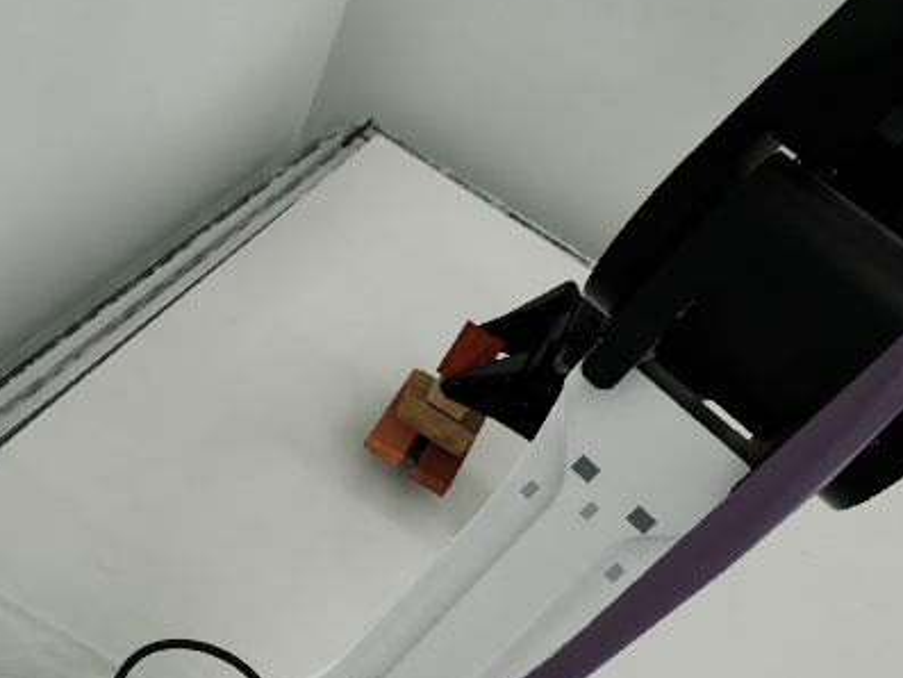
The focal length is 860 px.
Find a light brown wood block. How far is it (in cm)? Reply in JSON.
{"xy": [449, 440], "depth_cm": 62.4}
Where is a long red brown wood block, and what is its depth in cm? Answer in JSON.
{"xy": [428, 472], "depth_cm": 61.4}
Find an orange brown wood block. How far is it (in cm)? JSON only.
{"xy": [385, 440], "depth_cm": 61.8}
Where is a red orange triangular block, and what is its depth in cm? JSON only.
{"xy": [487, 346], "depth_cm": 56.7}
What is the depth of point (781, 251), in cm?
21.2
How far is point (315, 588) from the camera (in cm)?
57.6
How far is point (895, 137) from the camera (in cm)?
23.7
